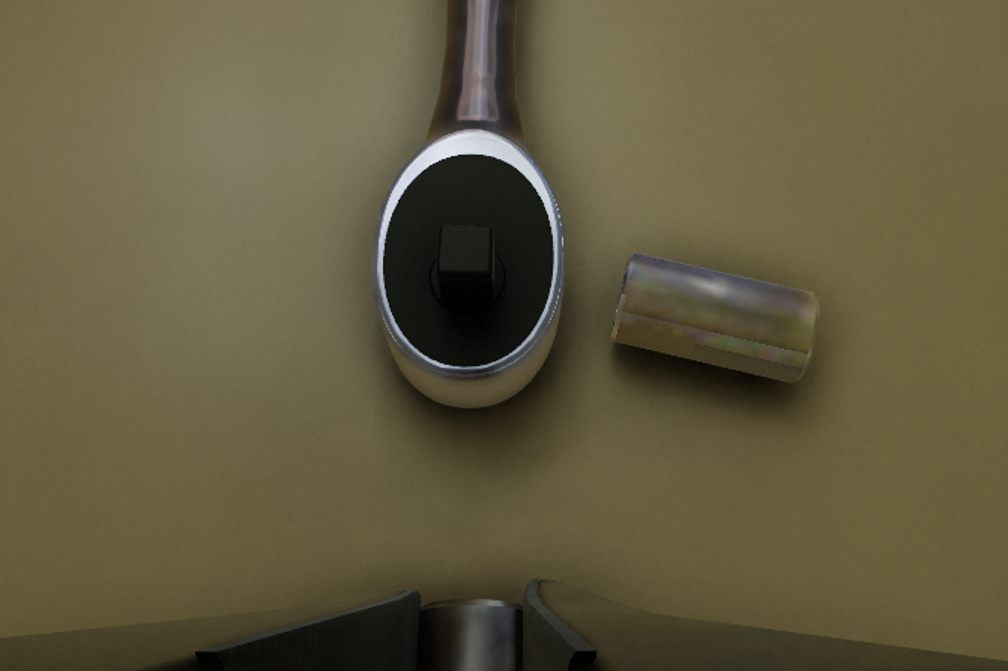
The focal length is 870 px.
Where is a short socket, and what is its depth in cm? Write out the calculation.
Position in the image: (753, 326)
Edges: (618, 296), (815, 340)
Span in pixels = sqrt((815 - 618)**2 + (340 - 296)**2) = 202 px
Real span ~ 2.4 cm
Distance = focal length * real span / span in pixels = 870 * 2.4 / 202 = 10.3 cm
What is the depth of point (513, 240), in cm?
10.6
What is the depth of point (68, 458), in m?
0.11
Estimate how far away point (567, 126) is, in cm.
13.3
